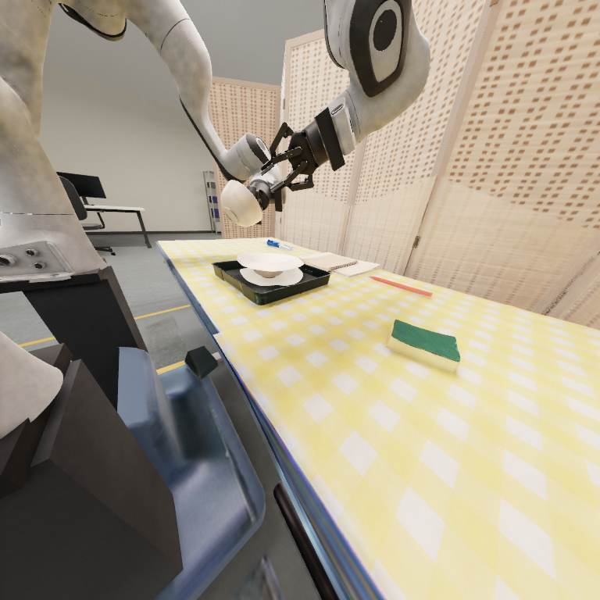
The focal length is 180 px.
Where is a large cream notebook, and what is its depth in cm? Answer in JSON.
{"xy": [359, 269], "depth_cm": 70.9}
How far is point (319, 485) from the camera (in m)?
0.146
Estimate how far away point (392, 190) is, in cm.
79.5
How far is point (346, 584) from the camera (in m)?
0.108
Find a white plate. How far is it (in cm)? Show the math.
Pixel: (280, 262)
Opposite edges: (239, 262), (302, 262)
Apparent size = 302 - 239 = 63 px
Physical size ≈ 19.0 cm
Distance from the camera = focal length * physical size / apparent size = 180 * 19.0 / 63 = 54.3 cm
